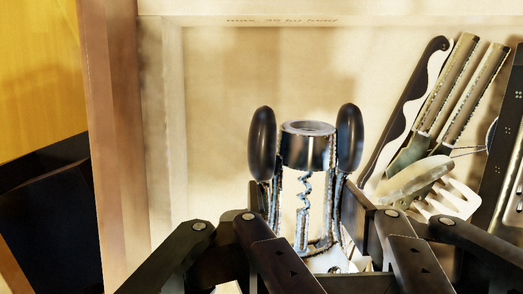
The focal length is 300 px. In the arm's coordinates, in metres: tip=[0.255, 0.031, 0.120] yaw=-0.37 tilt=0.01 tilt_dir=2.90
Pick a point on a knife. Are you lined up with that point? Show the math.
Knife: pixel (434, 48)
Going straight down, the gripper lands at: (275, 136)
Error right in the image ~ 0.144 m
Error up in the image ~ 0.086 m
Image right, in the arm's axes = (cos(yaw), sin(yaw)) = (cos(-0.37), sin(-0.37)) = (0.932, -0.362)
Image up, in the arm's axes = (-sin(yaw), cos(yaw)) = (0.362, 0.932)
Move = error right * image right + error up * image up = 0.144 * (0.932, -0.362) + 0.086 * (0.362, 0.932) = (0.165, 0.028) m
Target = tip + move = (0.255, 0.031) + (0.165, 0.028) = (0.420, 0.059) m
Length of the move = sqrt(0.165**2 + 0.028**2) = 0.167 m
Lined up (within 0.02 m)? 0.167 >= 0.02, so no
